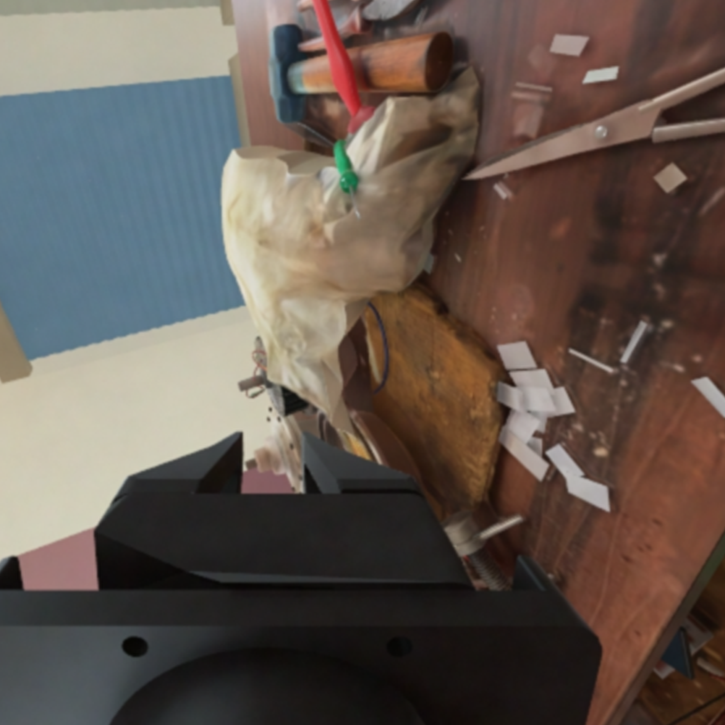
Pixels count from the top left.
**Question:** Measure how far the cardboard sheet at [444, 385] and the translucent plastic bag at [296, 246] are from each other.
**Answer:** 18.5cm

**Question:** Measure how far point [324, 489] and point [421, 683] are from each other.
**Answer:** 4.7cm

**Question:** Measure how far point [466, 373] and point [99, 568] are from each other.
**Answer:** 30.8cm

**Question:** Measure how far point [290, 212] and point [237, 243] are from each other.
**Answer:** 8.3cm

**Question:** Check: the cardboard sheet at [444, 385] nearer than 90cm to camera?
**Answer:** Yes

**Question:** Depth to point [466, 373], please.
**Answer:** 35.0cm

**Question:** The translucent plastic bag at [296, 246] vs point [691, 122], which is nearer the lens?
**Answer:** Point [691, 122]

